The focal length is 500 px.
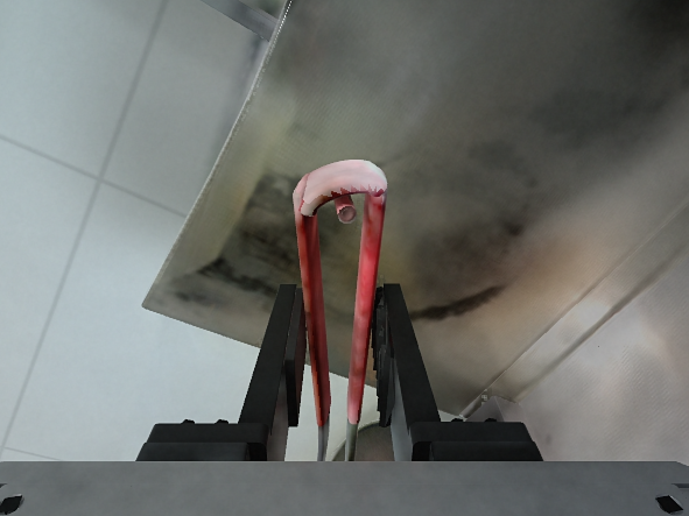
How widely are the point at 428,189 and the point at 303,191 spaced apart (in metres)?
0.238

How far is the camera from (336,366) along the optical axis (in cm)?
47.3

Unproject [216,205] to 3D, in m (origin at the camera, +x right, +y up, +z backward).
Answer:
(-0.094, 0.038, -0.362)

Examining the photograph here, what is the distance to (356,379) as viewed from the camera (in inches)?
7.69

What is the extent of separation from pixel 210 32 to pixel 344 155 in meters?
0.131

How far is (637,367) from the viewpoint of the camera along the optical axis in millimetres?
435

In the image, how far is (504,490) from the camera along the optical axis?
0.309 feet

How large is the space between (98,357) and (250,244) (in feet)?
0.847

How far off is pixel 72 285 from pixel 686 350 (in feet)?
1.775

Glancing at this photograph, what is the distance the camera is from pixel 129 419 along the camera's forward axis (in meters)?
0.580

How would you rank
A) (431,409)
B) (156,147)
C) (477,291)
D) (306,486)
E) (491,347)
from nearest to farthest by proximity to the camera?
(306,486), (431,409), (156,147), (477,291), (491,347)

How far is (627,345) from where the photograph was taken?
45.1 centimetres

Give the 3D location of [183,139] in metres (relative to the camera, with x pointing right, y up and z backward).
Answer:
(-0.129, 0.095, -0.397)

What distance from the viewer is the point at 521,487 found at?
0.311ft

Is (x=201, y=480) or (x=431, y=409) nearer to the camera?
(x=201, y=480)

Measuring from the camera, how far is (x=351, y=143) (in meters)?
0.345

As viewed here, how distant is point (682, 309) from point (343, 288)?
0.943ft

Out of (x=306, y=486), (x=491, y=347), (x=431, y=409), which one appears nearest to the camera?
(x=306, y=486)

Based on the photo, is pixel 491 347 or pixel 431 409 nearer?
pixel 431 409

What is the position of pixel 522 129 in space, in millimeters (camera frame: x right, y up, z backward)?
(126, 91, -352)

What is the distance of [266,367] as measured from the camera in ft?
0.462

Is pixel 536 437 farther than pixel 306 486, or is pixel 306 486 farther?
pixel 536 437

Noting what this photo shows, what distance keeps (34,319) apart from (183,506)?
0.482 meters
